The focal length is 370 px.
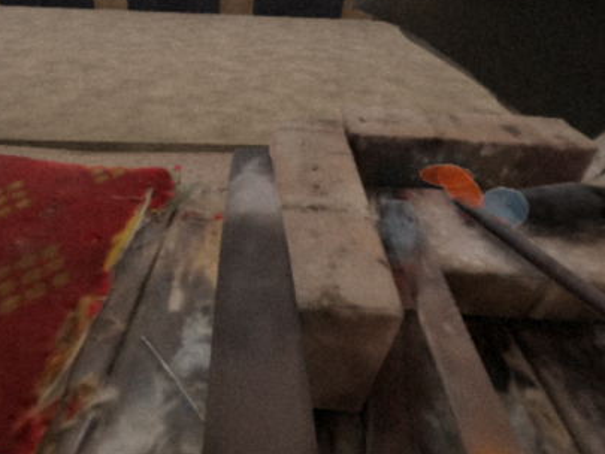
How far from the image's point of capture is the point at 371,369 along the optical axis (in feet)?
0.675

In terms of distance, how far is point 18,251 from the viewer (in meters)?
0.284

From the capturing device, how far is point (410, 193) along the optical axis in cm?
32.5

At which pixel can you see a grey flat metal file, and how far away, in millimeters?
(257, 390), 81 millimeters

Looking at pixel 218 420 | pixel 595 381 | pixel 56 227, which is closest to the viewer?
pixel 218 420

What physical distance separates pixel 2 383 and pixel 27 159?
10.71 inches

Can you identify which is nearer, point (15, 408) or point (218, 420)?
point (218, 420)

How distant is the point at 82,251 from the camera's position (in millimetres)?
292

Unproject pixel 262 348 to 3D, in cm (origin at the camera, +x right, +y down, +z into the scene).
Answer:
(-1.0, 2.7, 8.8)

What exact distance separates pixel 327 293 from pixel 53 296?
213 mm

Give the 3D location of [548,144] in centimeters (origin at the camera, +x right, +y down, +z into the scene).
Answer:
(19.2, -7.0, 32.5)

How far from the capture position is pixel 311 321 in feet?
0.582

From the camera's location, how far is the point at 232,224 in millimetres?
121

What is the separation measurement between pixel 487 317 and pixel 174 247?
0.252 metres

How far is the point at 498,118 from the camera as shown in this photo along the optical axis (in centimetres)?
35.2

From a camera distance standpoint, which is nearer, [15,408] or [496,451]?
[496,451]

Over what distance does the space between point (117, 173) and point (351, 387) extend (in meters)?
0.311

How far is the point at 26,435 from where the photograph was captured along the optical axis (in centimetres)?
19.1

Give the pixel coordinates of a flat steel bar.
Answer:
(444, 320)

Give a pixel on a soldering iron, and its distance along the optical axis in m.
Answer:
(563,278), 0.249 m
